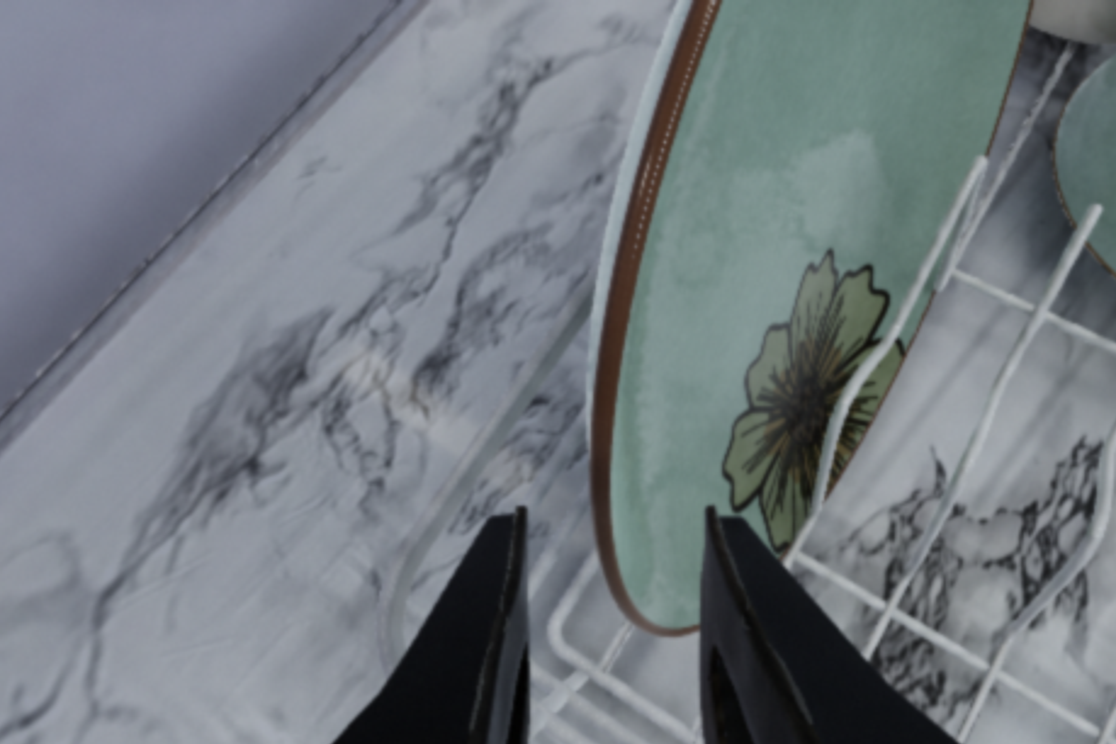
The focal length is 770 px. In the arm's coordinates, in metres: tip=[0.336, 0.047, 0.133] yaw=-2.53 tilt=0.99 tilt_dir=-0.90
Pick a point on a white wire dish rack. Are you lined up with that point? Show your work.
White wire dish rack: at (1107, 477)
Spot straight below the gripper: (622, 590)
Gap right in the picture ≈ 0.107 m
Gap up in the picture ≈ 0.027 m
Picture right, in the arm's axes = (cos(yaw), sin(yaw)) = (cos(-2.53), sin(-2.53)) = (-0.819, -0.574)
Picture up, in the arm's axes = (-sin(yaw), cos(yaw)) = (0.574, -0.819)
Move = gap right · picture right + gap up · picture up = 0.107 · (-0.819, -0.574) + 0.027 · (0.574, -0.819) = (-0.072, -0.084) m
Target = tip + move = (0.336, 0.047) + (-0.072, -0.084) = (0.264, -0.037) m
Distance to move = √((-0.072)² + (-0.084)²) = 0.111 m
Lined up (within 0.02 m)? 0.111 ≥ 0.02, so no
